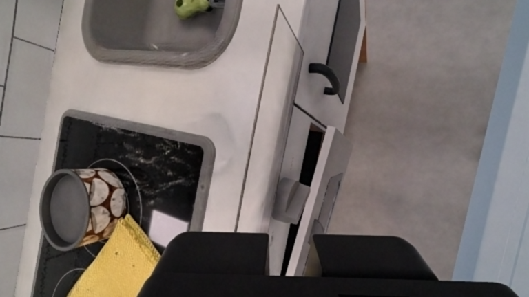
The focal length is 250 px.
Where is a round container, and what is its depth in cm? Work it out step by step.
Pixel: (67, 221)
Edge pixels: (39, 210), (125, 208)
Size in pixels = √((125 - 39)² + (210 - 208)²) = 86 px
True size ≈ 7.1 cm
Distance = focal length × true size / size in pixels = 250 × 7.1 / 86 = 20.6 cm
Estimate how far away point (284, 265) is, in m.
0.415
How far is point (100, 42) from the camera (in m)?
0.252
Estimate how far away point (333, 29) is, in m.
0.287
